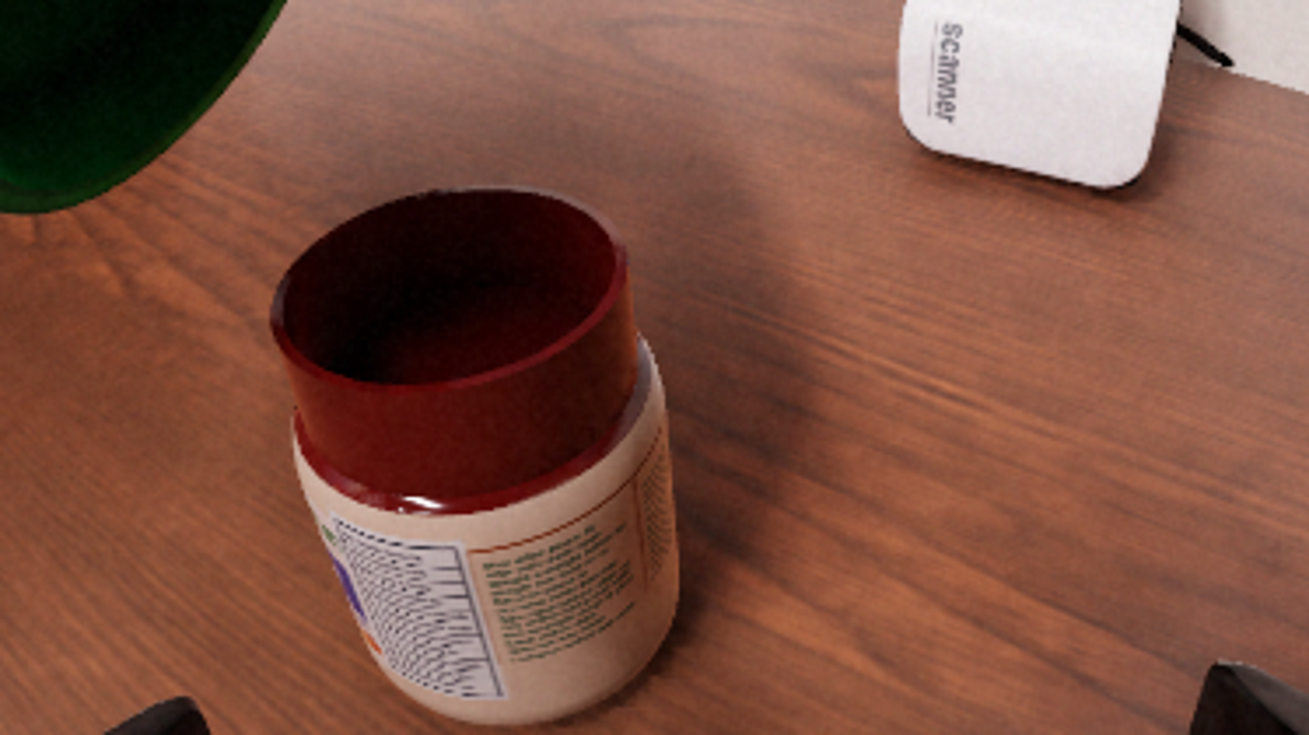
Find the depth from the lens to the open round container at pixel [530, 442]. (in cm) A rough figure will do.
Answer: It's 16 cm away.
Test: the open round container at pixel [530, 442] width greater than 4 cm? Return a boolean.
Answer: True
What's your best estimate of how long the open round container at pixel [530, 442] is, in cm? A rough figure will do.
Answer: Best guess, 10 cm.
